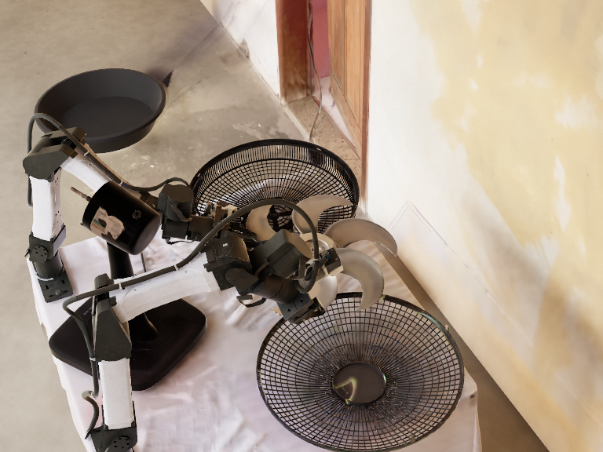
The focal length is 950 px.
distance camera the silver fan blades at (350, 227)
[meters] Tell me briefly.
2.18 metres.
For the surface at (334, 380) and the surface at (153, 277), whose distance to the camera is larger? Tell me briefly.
The surface at (334, 380) is the farther one.
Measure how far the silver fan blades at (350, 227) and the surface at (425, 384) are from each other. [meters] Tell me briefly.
They're about 0.40 metres apart.
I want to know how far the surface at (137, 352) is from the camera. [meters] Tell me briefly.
2.08 metres or so.
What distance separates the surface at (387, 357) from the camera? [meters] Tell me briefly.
That's 2.09 metres.
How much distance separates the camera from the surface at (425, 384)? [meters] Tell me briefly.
2.03 metres from the camera.
